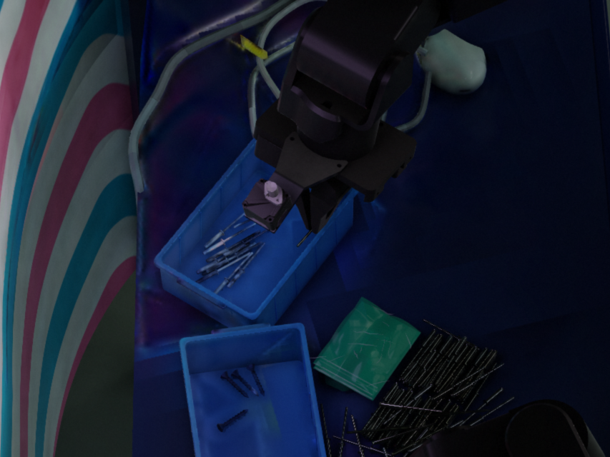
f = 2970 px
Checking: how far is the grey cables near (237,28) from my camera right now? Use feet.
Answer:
7.8 feet.
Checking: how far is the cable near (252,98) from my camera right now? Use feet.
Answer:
7.7 feet.
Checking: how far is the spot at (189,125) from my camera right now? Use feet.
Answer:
7.6 feet.
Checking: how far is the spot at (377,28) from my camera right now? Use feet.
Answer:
6.7 feet.
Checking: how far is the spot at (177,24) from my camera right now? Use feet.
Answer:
7.8 feet.
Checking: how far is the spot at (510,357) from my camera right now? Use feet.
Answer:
7.3 feet.
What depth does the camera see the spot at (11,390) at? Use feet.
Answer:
7.7 feet.
